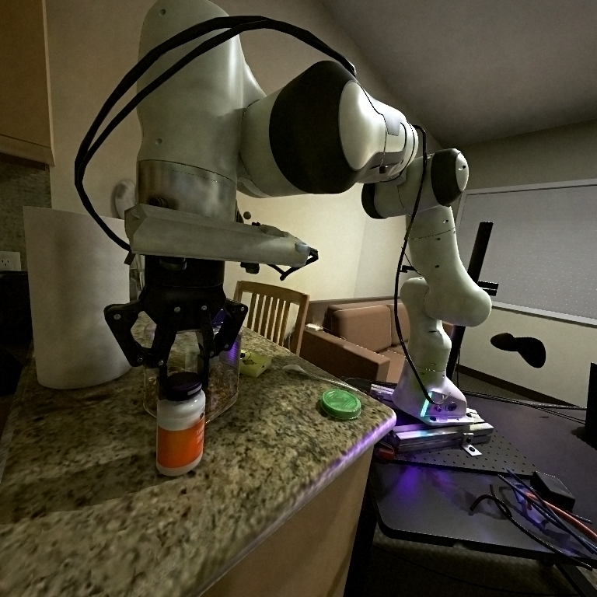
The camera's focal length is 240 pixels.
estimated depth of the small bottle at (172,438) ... 263 millimetres
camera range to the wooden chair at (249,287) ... 1394 millimetres
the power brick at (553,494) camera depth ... 554 millimetres
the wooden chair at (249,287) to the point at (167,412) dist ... 1160 millimetres
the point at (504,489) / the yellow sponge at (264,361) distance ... 649 millimetres
